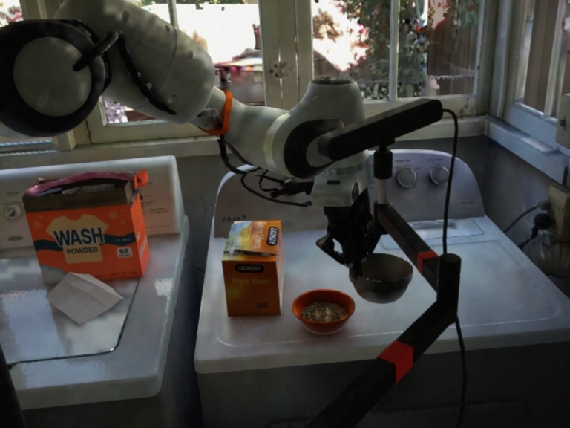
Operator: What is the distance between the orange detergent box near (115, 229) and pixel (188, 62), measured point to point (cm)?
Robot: approx 66.9 cm
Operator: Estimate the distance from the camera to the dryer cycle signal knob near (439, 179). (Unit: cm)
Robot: Approximately 145.2 cm.
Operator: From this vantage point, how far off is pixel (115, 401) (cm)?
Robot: Its depth is about 96.9 cm.
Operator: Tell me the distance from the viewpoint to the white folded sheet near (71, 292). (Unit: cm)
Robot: Somewhere near 119.9 cm.
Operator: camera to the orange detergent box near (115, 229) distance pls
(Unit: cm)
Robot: Close to 121.6 cm.
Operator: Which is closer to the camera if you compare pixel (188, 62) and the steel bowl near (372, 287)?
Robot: Pretty sure it's pixel (188, 62).
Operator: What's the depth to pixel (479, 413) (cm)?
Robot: Its depth is about 105.9 cm.
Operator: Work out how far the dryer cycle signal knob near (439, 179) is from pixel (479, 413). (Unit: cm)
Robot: It's about 61.2 cm.
